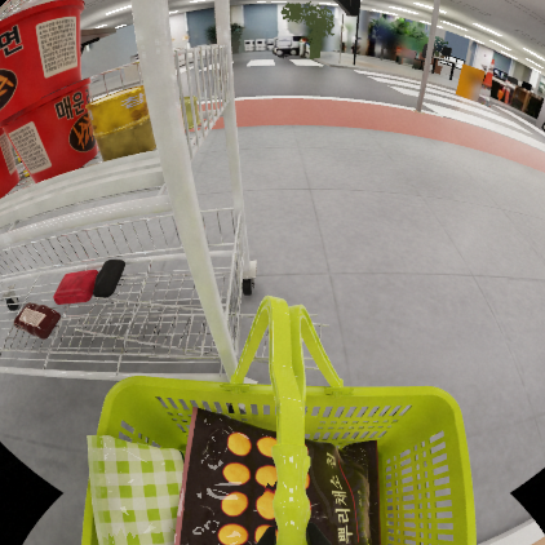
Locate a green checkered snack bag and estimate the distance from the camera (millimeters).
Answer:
(137,477), 188 millimeters

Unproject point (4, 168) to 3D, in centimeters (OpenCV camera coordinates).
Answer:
(-34.9, -15.8, 26.6)

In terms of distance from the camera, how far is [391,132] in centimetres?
147.3

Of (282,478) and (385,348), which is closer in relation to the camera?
(282,478)

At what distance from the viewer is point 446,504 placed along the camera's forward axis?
297mm

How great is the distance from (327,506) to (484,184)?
4.679 feet

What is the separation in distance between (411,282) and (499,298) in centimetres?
25.6

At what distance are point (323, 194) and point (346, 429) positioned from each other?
75.3cm

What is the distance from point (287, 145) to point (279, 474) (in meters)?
1.317

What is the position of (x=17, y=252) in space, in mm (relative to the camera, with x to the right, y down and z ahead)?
(-949, -129, 831)

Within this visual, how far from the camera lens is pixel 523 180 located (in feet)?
4.067

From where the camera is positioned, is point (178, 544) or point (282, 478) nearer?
point (282, 478)

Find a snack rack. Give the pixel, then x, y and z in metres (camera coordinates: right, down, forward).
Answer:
(159, 61), at (-0.058, -0.112, 0.121)

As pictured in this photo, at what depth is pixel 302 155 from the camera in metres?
1.145

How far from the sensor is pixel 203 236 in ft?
0.700

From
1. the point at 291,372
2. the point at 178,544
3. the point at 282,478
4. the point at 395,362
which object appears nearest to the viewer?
the point at 282,478

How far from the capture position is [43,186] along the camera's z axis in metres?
0.235

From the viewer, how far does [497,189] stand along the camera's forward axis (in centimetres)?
107.1

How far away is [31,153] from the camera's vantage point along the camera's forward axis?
0.748ft
